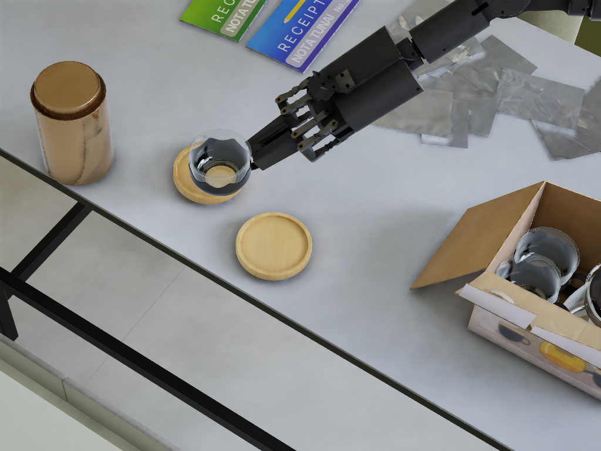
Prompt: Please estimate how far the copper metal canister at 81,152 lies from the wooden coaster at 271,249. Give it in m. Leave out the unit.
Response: 0.26

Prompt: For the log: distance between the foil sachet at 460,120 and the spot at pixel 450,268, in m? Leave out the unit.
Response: 0.28

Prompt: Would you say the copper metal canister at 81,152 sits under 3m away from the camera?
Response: Yes

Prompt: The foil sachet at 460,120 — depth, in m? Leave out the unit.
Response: 1.57

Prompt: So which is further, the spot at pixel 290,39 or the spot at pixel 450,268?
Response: spot at pixel 290,39

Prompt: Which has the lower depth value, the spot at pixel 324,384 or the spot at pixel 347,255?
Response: spot at pixel 347,255

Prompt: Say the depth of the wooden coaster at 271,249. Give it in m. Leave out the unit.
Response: 1.43

